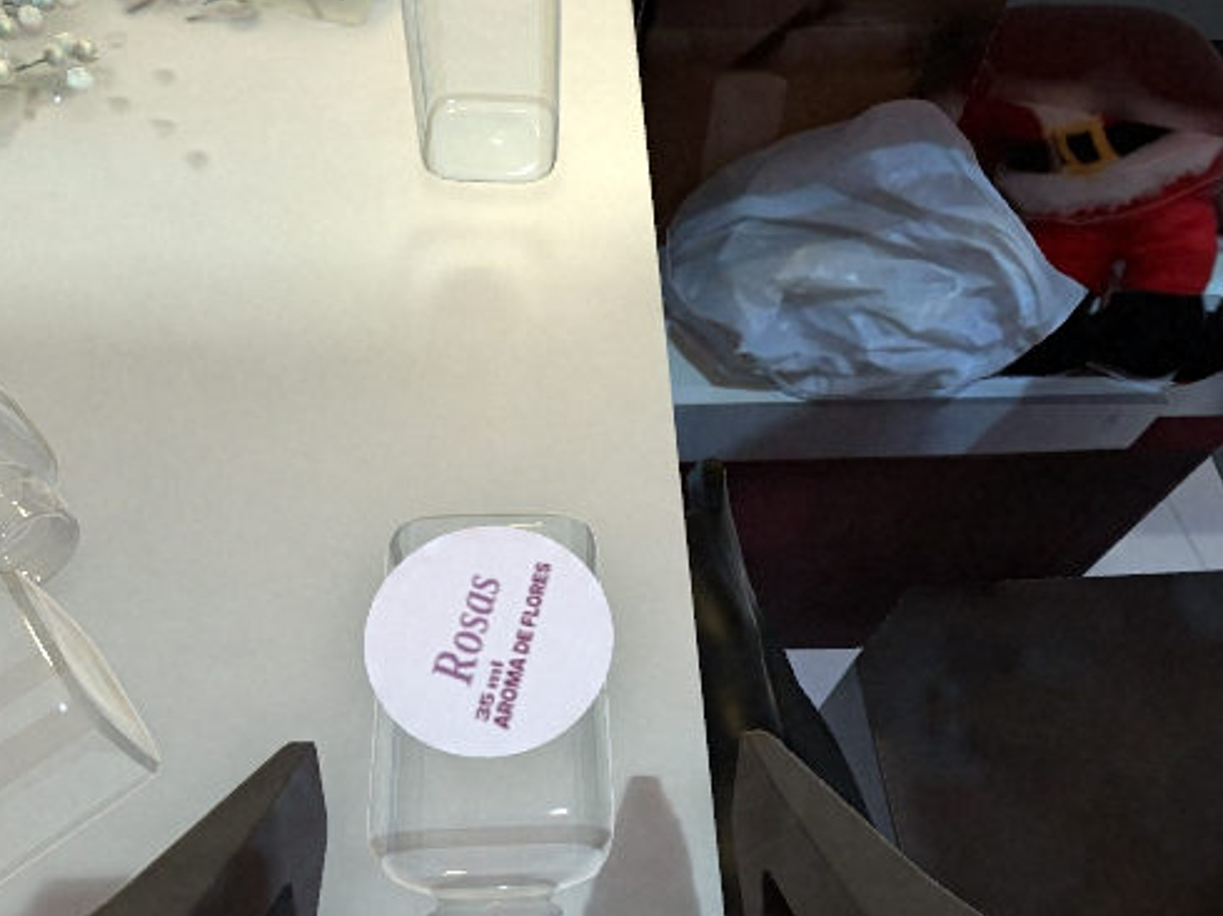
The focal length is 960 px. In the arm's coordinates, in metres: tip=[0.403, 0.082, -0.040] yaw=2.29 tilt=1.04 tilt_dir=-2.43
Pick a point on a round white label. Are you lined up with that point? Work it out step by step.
Round white label: at (505, 612)
Going straight down, the gripper lands at: (533, 829)
Gap right in the image ≈ -0.003 m
Gap up in the image ≈ 0.020 m
Image right, in the arm's axes = (cos(yaw), sin(yaw)) = (cos(2.29), sin(2.29)) = (-0.659, 0.752)
Image up, in the arm's axes = (-sin(yaw), cos(yaw)) = (-0.752, -0.659)
Move = gap right × image right + gap up × image up = -0.003 × (-0.659, 0.752) + 0.020 × (-0.752, -0.659) = (-0.013, -0.015) m
Target = tip + move = (0.403, 0.082) + (-0.013, -0.015) = (0.390, 0.067) m
Length of the move = √((-0.013)² + (-0.015)²) = 0.01985 m
Lined up (within 0.02 m)? 0.01985 < 0.02, so yes
